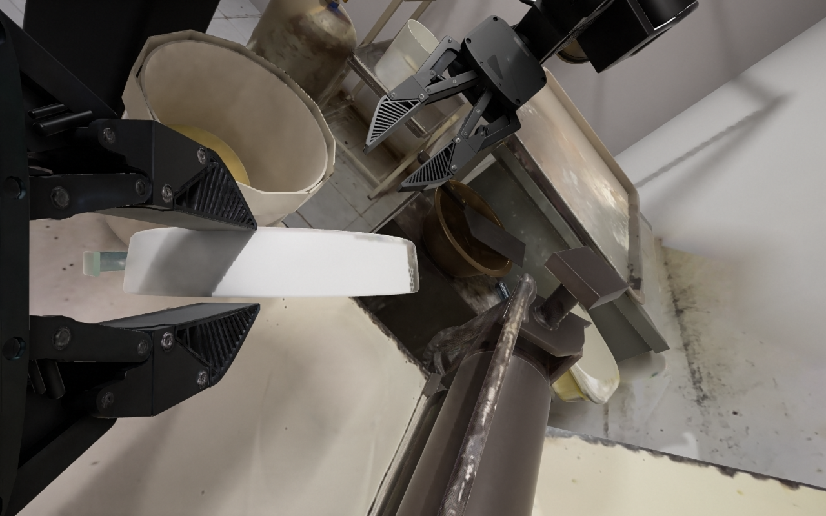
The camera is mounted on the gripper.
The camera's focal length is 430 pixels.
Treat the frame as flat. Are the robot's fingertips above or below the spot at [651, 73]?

In the frame, the robot's fingertips are below the spot at [651, 73].

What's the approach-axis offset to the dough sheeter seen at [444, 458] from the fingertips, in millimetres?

Something like 126 millimetres.

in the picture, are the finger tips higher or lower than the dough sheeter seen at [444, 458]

The finger tips are higher in the picture.

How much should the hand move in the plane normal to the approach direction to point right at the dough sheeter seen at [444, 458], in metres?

Move the gripper 0.101 metres to the right and 0.140 metres down.

